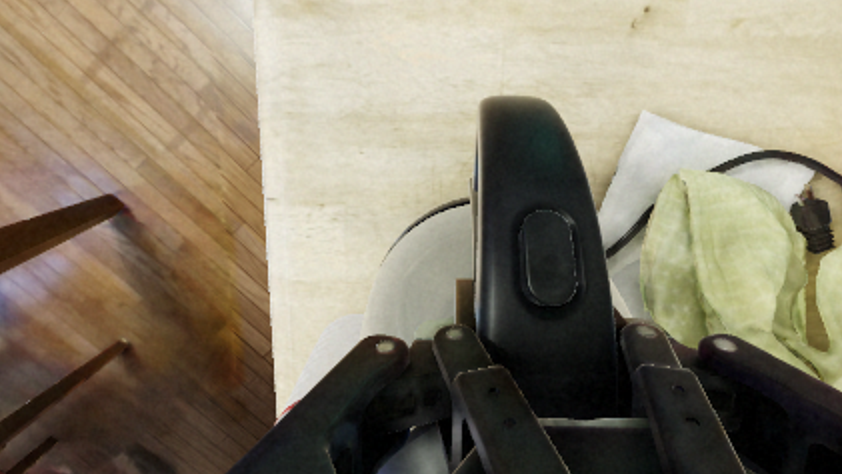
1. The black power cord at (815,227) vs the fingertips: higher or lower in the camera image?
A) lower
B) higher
B
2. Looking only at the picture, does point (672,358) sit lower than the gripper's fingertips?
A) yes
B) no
A
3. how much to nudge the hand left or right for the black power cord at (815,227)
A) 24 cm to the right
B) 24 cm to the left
A
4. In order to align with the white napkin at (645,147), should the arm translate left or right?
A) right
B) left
A
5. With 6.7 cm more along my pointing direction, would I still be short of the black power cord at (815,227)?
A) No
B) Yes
B
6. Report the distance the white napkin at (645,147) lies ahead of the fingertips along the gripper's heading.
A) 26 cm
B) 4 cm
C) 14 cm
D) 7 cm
C
